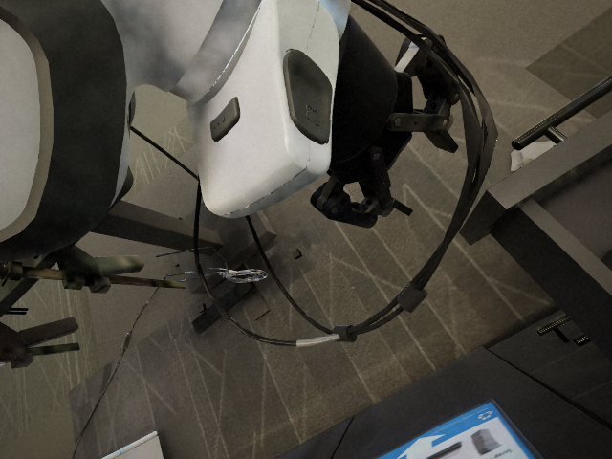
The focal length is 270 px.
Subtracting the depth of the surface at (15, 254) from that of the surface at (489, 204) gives 12.1cm.
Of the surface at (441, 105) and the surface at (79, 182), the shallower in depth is the surface at (79, 182).
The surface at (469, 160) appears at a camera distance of 14.6cm.
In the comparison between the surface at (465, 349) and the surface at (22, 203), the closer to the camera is the surface at (22, 203).
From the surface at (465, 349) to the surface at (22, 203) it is 104.9cm.
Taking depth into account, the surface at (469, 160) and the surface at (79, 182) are 17.5cm apart.
